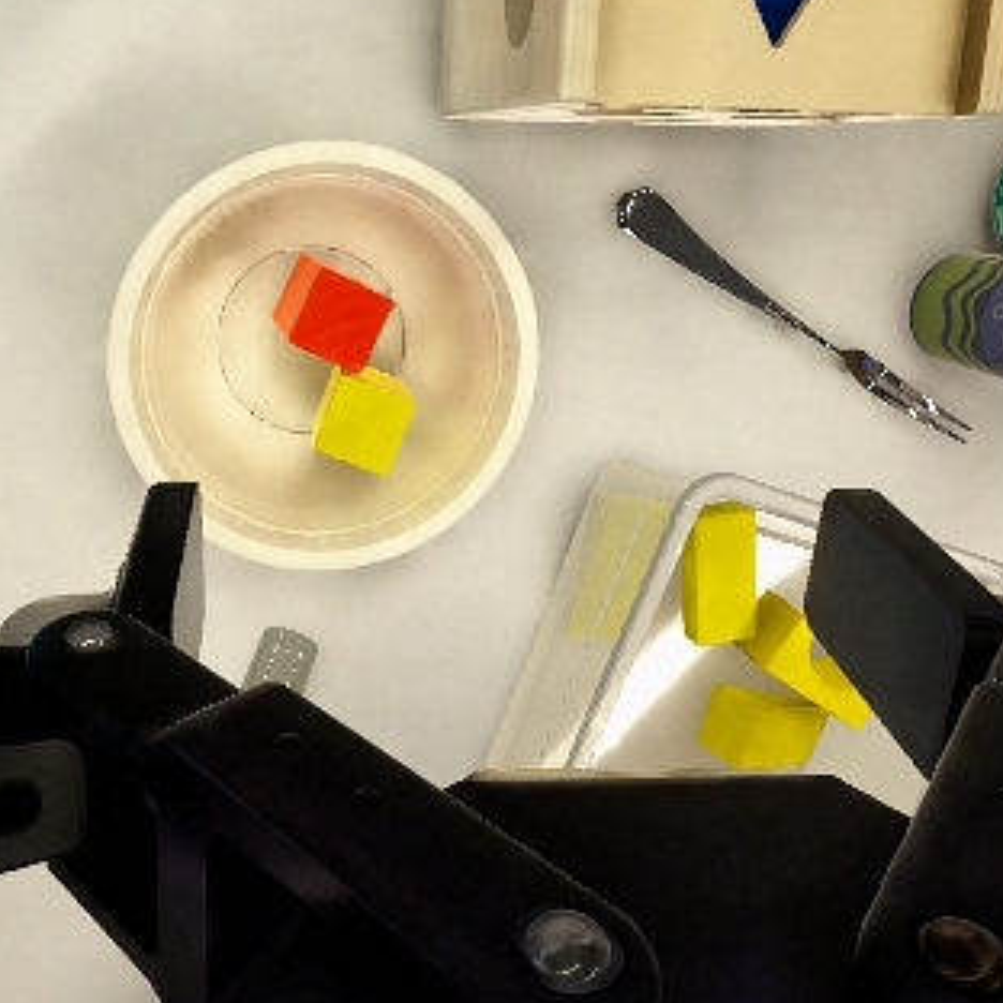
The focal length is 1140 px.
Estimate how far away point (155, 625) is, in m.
0.119
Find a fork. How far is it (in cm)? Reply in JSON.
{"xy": [670, 236], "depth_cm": 47.9}
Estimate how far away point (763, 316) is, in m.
0.497
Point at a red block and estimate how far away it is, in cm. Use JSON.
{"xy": [313, 290], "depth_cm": 39.2}
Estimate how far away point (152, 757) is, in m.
0.093
